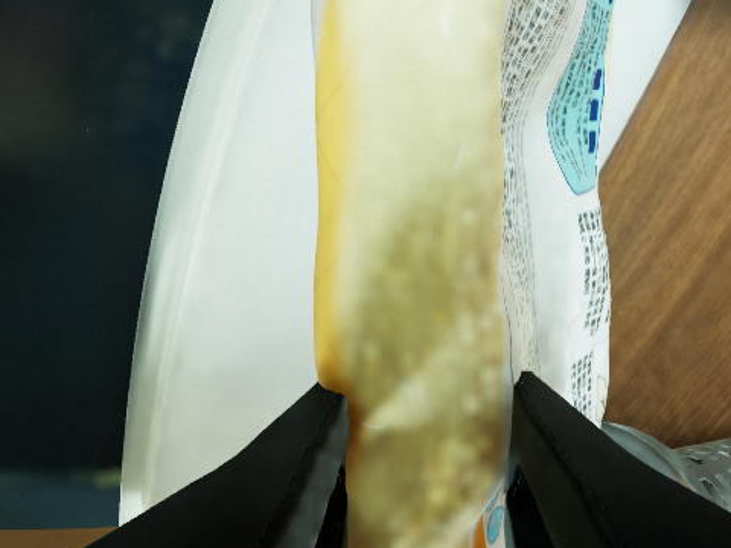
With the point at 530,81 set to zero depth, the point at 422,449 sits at -3 centimeters.
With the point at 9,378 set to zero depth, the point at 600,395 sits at -29 centimeters.
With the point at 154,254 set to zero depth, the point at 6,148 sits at -9 centimeters.
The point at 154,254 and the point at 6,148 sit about 14 centimeters from each other.
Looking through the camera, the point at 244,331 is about 47 centimeters away.
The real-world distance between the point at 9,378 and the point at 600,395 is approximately 48 centimeters.
